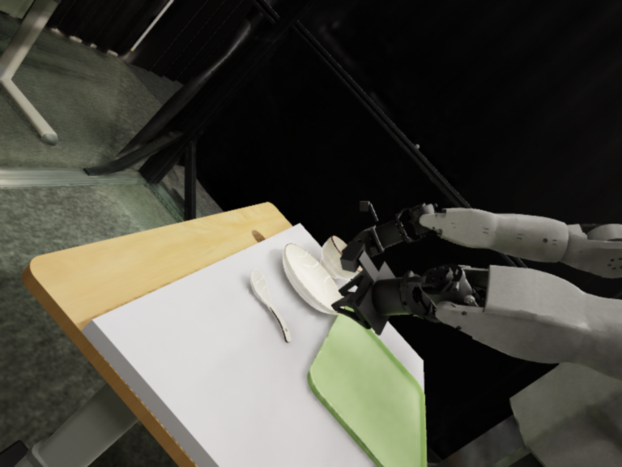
> In the actual world, the point at (18, 403) is how far from the green tray at (376, 411)?
A: 1.14 metres
B: 0.77 metres
B
> Give the depth of the white ceramic saucer at (312, 290) relative to the camera.
A: 0.44 metres
B: 0.92 metres
C: 1.93 metres
D: 4.04 metres
B
> Compared with the point at (607, 263), is the green tray at (376, 411) closer to the camera?
A: No
B: Yes
B
> What distance separates the white ceramic spoon at (257, 274) from the camera?
A: 0.35 metres
B: 0.76 metres
B
